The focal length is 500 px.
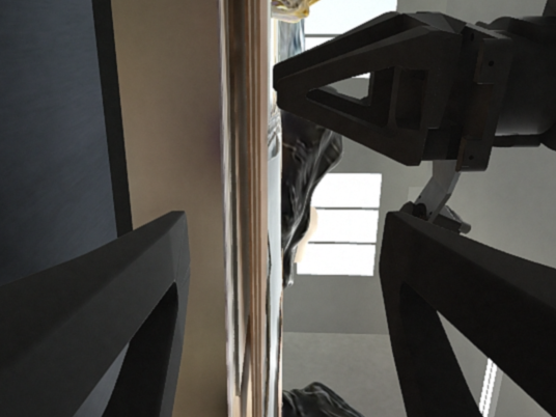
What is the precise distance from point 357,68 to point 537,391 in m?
0.21

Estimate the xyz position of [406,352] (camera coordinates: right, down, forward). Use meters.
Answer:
(0.021, 0.024, 0.084)

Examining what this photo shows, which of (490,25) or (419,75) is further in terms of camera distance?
(490,25)

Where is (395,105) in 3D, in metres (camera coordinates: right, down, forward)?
(0.059, -0.052, 0.252)

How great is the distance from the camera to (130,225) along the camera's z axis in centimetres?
23.5

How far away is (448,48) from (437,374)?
188 mm

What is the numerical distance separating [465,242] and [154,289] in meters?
0.04

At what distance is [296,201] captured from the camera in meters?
0.98

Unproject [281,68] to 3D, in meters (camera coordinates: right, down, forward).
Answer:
(0.002, -0.080, 0.284)

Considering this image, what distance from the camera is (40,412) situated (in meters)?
0.04

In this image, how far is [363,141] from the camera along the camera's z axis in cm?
25.9

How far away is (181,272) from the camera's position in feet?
0.29

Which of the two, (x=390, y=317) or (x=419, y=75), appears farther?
(x=419, y=75)

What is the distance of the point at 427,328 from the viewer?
0.277 feet

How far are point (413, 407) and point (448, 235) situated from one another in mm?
29

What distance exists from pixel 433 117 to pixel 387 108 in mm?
60

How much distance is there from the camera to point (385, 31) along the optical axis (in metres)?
0.28

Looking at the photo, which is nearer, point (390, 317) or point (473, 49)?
point (390, 317)

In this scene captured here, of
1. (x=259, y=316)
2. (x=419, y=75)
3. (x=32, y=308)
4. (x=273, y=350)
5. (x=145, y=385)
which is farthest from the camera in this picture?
(x=273, y=350)

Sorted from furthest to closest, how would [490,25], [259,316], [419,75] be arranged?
[490,25]
[419,75]
[259,316]

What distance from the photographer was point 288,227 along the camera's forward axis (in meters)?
0.99

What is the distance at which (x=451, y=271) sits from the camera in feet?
0.21

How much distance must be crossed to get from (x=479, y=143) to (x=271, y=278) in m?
0.15
